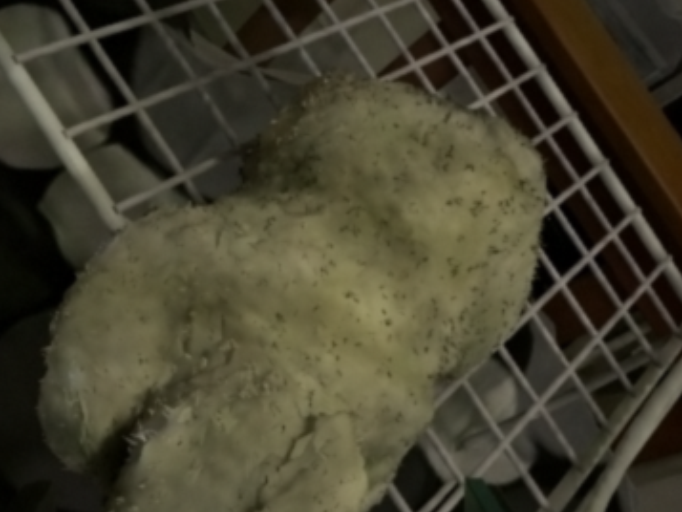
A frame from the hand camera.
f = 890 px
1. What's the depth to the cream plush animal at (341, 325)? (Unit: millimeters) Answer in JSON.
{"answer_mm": 204}
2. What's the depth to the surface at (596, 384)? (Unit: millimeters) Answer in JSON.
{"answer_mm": 467}
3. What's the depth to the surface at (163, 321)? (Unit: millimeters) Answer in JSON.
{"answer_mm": 211}
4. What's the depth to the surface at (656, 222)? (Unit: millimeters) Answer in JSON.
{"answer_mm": 576}
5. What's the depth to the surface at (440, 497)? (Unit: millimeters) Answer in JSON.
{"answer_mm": 529}
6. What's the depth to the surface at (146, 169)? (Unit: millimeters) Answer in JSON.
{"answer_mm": 448}
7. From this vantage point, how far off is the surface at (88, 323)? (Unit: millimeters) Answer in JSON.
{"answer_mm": 210}
